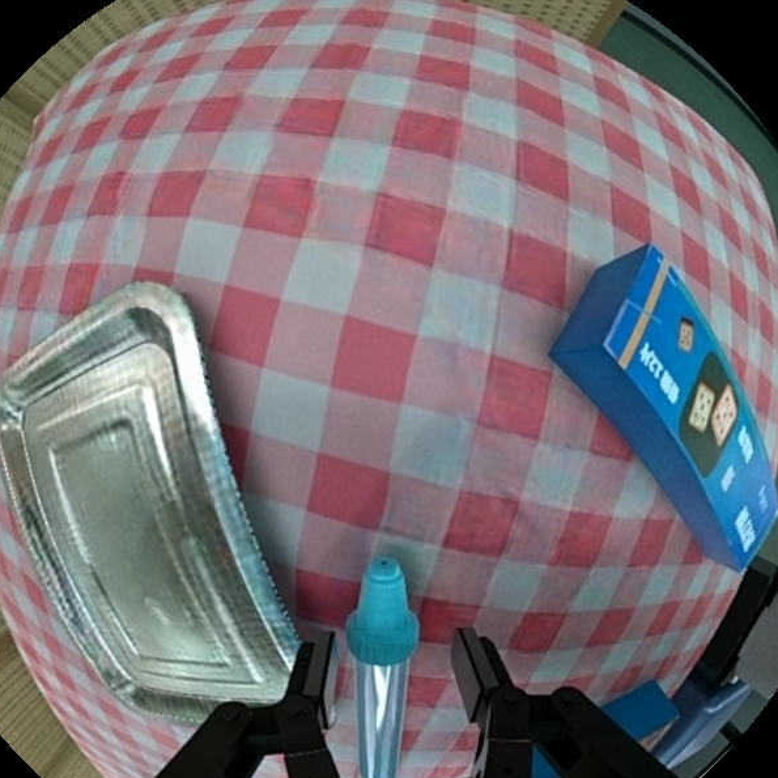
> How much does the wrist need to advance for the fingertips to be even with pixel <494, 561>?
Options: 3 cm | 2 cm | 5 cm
3 cm
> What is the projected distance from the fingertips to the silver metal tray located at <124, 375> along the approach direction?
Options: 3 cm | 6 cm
3 cm
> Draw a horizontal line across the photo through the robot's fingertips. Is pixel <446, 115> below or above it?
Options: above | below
above
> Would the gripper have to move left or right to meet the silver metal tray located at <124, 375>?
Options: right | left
left
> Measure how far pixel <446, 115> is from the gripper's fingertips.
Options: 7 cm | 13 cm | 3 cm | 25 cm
25 cm
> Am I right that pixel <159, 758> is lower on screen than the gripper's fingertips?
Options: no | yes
yes
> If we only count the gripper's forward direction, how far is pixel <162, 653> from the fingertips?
3 cm
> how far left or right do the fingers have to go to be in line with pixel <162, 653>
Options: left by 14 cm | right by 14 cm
left by 14 cm
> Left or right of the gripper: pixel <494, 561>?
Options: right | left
right
